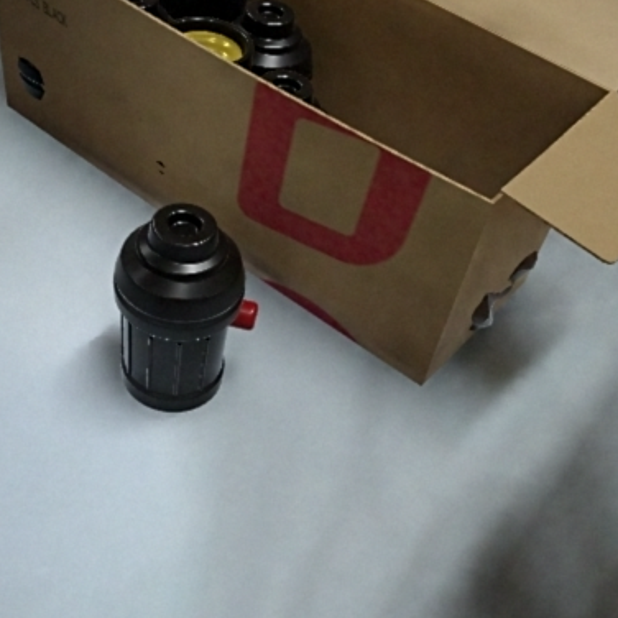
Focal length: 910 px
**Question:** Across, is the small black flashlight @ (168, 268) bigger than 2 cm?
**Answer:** yes

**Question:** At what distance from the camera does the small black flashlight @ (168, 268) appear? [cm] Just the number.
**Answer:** 25.5

